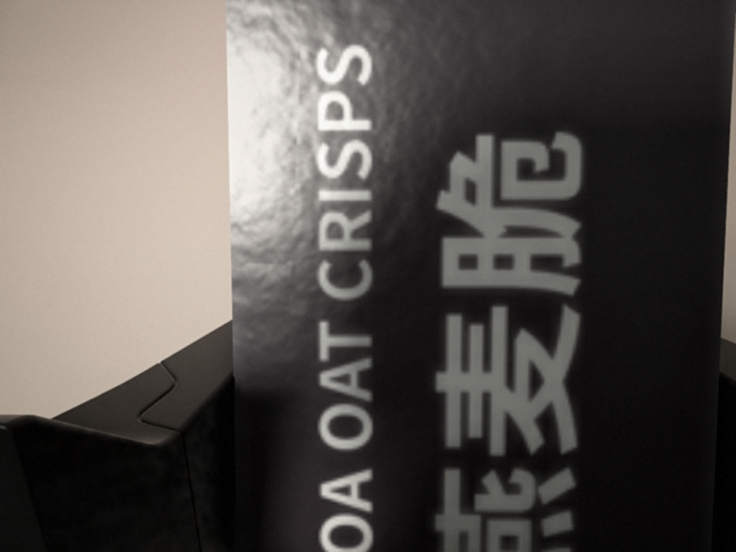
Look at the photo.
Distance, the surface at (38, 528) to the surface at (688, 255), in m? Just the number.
0.068
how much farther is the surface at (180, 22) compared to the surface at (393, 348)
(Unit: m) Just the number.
0.166
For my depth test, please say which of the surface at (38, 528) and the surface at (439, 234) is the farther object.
surface at (439, 234)
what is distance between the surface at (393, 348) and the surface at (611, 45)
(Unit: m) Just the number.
0.042
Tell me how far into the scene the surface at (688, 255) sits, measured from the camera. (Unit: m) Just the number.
0.071
